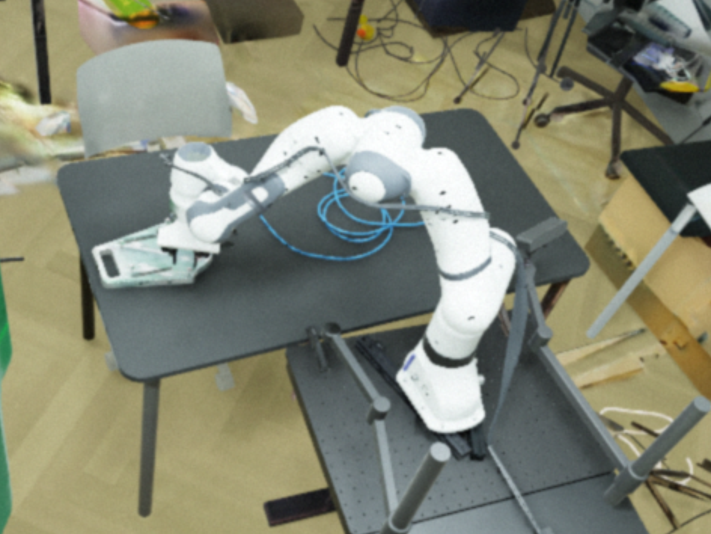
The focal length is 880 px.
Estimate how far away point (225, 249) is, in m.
2.20
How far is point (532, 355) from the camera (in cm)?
214.8
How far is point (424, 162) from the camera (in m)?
1.57
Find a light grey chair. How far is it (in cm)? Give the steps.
Location: (124, 80)
Endpoints: (157, 41), (170, 136)
Size in pixels = sqrt((170 - 157)^2 + (136 - 41)^2) = 96 px
True size: about 29.0 cm
Distance from the camera = focal length * true size / size in pixels = 880 * 29.0 / 96 = 265.8 cm
